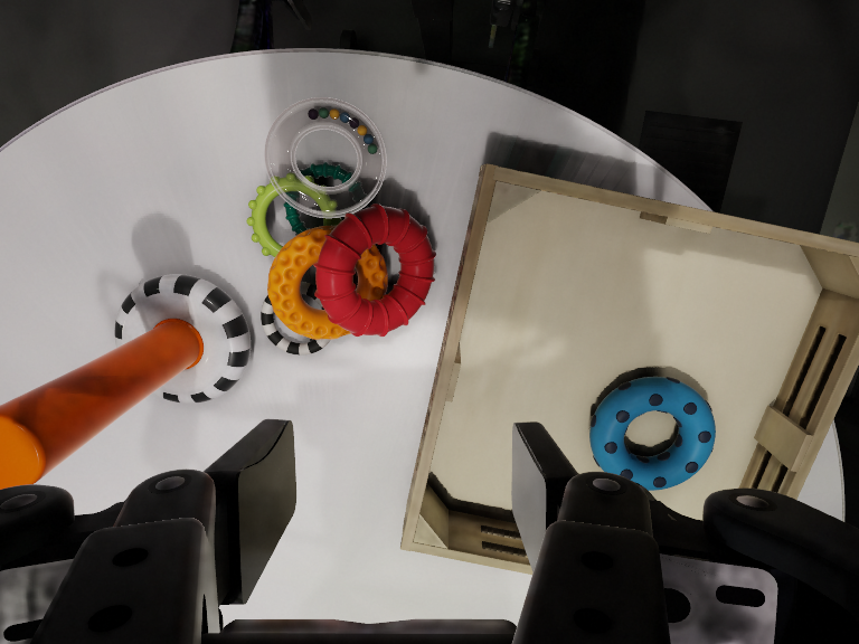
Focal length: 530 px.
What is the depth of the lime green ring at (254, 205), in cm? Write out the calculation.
Physical span ≈ 5.0 cm
Edge pixels: (261, 185), (265, 255)
Apparent span = sqrt((265 - 261)^2 + (255 - 185)^2) = 70 px
Distance from the camera = focal length * physical span / apparent span = 530 * 5.0 / 70 = 37.9 cm
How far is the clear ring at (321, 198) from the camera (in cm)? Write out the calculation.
Physical span ≈ 8.2 cm
Edge pixels: (263, 157), (386, 157)
Apparent span = 386 - 263 = 123 px
Distance from the camera = focal length * physical span / apparent span = 530 * 8.2 / 123 = 35.3 cm
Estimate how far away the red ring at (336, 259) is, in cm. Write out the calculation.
Physical span ≈ 9.2 cm
Edge pixels: (374, 203), (374, 335)
Apparent span = 335 - 203 = 132 px
Distance from the camera = focal length * physical span / apparent span = 530 * 9.2 / 132 = 36.9 cm
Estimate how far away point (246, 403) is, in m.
0.451
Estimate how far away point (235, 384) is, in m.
0.430
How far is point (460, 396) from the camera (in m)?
0.438
